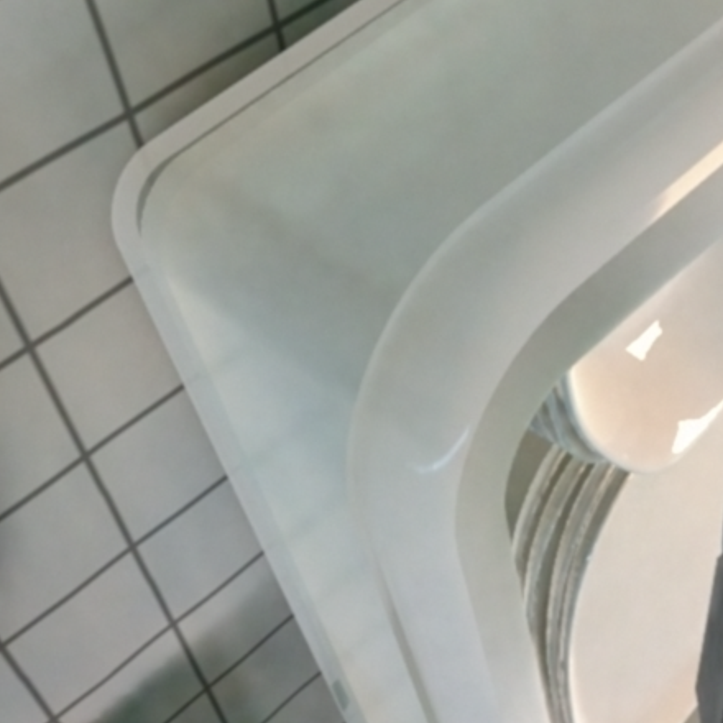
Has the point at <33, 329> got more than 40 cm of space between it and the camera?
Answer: No
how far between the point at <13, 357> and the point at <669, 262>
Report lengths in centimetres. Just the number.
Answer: 17.0
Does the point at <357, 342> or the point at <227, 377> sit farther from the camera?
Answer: point at <227, 377>
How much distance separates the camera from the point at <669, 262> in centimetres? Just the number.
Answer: 17.9
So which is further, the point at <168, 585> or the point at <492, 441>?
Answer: point at <168, 585>
